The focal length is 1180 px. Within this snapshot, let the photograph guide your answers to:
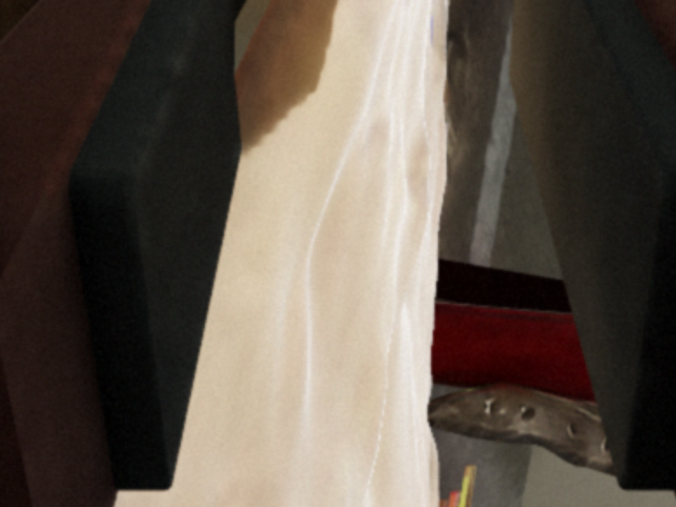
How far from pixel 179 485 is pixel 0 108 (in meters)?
0.056

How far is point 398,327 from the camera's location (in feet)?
0.656

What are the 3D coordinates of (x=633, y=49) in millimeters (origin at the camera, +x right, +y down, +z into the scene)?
(17, -11, 67)

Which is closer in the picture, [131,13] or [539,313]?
[131,13]

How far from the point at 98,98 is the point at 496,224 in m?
1.867

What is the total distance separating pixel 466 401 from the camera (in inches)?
30.86

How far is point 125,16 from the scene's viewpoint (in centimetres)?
7.1

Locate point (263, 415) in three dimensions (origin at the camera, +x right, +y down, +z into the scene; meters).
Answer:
(-0.008, 0.017, 0.123)

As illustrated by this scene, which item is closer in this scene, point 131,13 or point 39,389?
point 39,389

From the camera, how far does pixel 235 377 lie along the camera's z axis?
114 millimetres

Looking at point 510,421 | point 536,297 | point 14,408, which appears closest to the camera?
point 14,408

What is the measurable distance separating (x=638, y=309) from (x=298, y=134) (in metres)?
0.060

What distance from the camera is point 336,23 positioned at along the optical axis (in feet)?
0.368

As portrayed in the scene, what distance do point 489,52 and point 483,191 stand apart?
226 millimetres

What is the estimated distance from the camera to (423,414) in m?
0.244

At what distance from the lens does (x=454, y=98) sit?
4.939 ft

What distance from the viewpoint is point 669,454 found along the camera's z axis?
6.2 centimetres

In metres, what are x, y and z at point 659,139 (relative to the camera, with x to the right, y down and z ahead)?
(0.015, -0.005, 0.056)

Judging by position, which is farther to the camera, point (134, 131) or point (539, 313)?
point (539, 313)

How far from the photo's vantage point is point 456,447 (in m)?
1.918

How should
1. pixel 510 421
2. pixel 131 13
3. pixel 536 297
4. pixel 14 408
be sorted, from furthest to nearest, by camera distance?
pixel 536 297
pixel 510 421
pixel 131 13
pixel 14 408

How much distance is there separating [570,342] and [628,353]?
2.401 feet

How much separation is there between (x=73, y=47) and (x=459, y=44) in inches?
57.02
